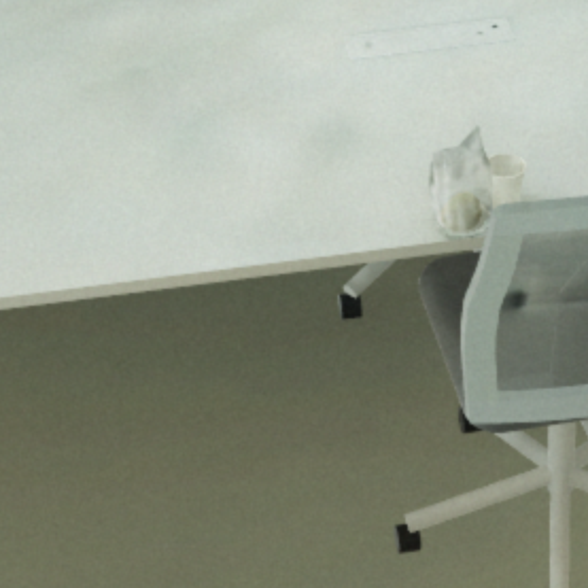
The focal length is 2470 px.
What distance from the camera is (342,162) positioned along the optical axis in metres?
4.08

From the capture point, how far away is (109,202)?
4013mm

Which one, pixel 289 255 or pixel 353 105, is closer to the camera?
pixel 289 255

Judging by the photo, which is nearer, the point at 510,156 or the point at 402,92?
the point at 510,156

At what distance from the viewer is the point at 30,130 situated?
4179 mm

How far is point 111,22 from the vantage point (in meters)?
4.43

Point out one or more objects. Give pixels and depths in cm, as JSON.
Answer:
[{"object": "long flat strip", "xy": [436, 35], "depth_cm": 435.7}, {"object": "clear plastic bag", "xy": [472, 206], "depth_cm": 388.1}]

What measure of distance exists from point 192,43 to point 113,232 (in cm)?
55.3

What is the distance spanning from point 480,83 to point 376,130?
22.4cm

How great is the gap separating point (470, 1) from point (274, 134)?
1.739ft

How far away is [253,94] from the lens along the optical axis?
4.24m

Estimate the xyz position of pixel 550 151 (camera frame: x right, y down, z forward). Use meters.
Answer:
(0.425, -0.235, 4.076)

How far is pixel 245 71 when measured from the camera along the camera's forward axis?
4.29 meters

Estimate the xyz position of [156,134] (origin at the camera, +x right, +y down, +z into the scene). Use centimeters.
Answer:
(-23.2, -26.8, 415.6)

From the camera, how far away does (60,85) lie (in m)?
4.28

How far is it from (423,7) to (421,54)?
0.15 m

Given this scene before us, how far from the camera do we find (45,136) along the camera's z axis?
4.16m
